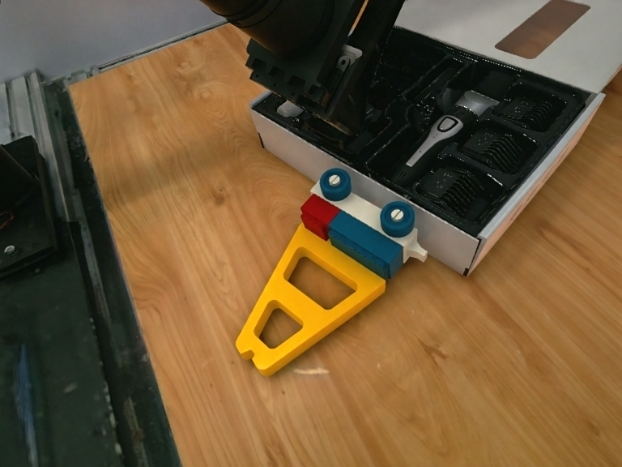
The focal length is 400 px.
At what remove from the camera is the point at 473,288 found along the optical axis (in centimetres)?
34.2

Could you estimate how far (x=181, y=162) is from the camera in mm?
476

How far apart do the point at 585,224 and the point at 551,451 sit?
203mm

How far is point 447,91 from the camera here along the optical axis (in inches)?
16.56

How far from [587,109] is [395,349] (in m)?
0.276

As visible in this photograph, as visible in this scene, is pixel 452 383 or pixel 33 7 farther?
pixel 33 7

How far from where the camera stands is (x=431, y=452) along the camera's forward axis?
0.276 m

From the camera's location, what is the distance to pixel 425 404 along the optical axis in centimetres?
29.4

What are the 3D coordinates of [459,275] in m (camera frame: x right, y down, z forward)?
(0.130, 0.037, 0.350)

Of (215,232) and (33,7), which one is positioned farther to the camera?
(33,7)

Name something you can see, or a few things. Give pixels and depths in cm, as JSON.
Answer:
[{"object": "guide comb", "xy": [436, 186], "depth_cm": 35.0}]

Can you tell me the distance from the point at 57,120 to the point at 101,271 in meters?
0.291

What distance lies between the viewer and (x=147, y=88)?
574 millimetres

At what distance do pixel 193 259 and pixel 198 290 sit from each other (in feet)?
0.121

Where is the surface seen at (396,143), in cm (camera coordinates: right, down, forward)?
(8.3, -8.7, 38.7)

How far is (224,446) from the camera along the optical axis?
0.294 m

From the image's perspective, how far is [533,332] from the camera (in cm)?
31.5
